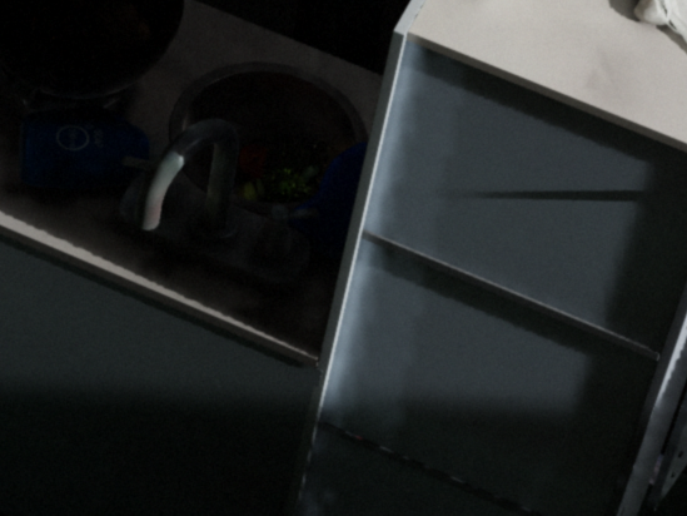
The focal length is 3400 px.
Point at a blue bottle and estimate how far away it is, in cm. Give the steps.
Pixel: (98, 149)
Edges: (19, 148), (148, 148)
Apparent span = 148 - 19 = 129 px
Actual span ≈ 10.5 cm
Depth = focal length · actual span / apparent span = 3400 · 10.5 / 129 = 276.7 cm
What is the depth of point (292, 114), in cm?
285.8
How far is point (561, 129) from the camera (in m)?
2.37
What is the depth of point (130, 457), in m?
2.84
